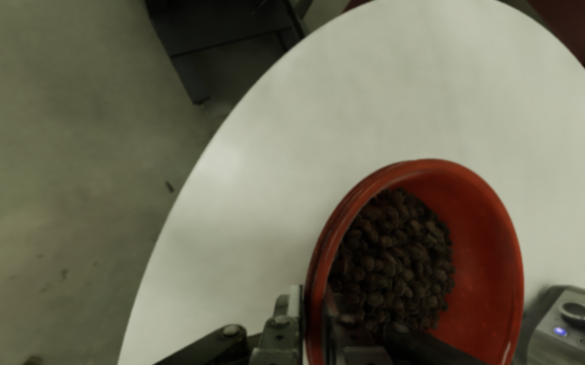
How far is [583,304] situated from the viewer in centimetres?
26.0

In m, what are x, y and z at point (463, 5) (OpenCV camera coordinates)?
(0.221, -0.228, 0.296)

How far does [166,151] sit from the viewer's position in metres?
0.849

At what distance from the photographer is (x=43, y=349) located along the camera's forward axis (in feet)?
2.357

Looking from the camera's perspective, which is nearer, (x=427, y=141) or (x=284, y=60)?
(x=284, y=60)

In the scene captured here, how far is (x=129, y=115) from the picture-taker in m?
0.819

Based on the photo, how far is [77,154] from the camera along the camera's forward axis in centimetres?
76.7

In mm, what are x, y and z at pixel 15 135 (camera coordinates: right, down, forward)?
(-798, -138, 722)

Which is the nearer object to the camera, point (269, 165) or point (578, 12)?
point (269, 165)

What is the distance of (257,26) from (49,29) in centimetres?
63.9

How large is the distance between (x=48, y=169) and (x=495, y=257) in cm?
105.0

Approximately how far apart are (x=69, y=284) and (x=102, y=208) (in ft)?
0.771

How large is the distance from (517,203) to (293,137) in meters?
0.327

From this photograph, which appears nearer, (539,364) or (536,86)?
(539,364)

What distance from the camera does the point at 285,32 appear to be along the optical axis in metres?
0.919

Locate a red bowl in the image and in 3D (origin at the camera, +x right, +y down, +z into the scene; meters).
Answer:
[498,269], at (0.152, 0.063, 0.171)

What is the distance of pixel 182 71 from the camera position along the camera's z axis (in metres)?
0.786

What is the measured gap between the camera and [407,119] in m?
0.254
